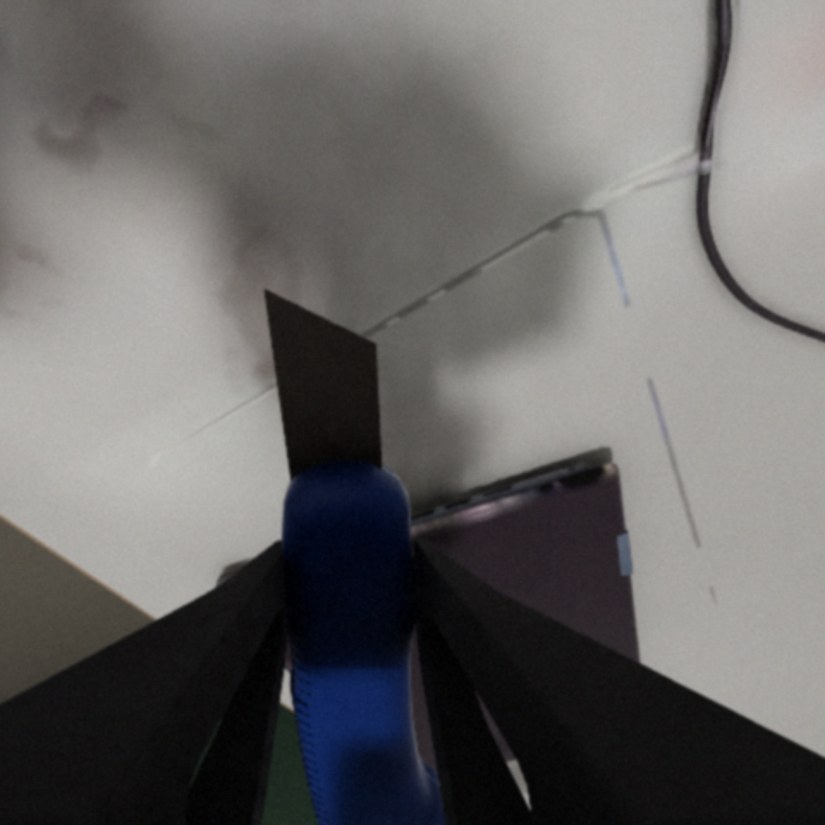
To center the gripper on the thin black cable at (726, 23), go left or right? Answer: right
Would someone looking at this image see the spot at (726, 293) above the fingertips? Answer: yes
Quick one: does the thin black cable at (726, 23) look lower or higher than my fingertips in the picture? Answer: higher
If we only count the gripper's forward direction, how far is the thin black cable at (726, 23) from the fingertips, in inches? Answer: 3.7
